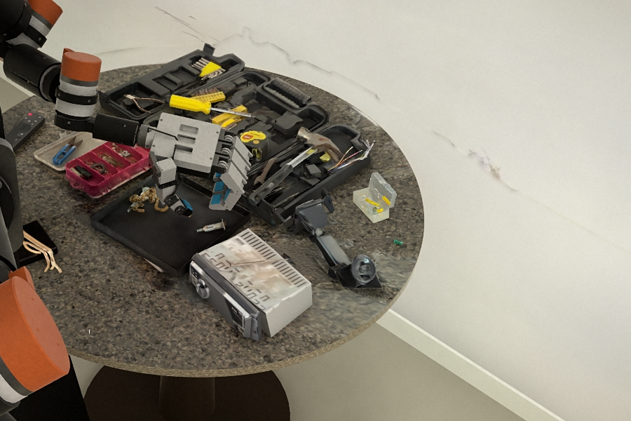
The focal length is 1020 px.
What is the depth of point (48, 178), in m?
2.084
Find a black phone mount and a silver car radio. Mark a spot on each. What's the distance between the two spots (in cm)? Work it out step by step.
Black phone mount: at (343, 268), depth ≈ 190.0 cm
Silver car radio: at (250, 290), depth ≈ 180.2 cm
Offset in the image plane ≈ 17.3 cm
Depth offset = 190.0 - 180.2 = 9.8 cm
Distance = √(offset in the image plane² + depth offset²) = √(17.3² + 9.8²) = 19.9 cm
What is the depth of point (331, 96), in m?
2.389
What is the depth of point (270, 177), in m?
2.050
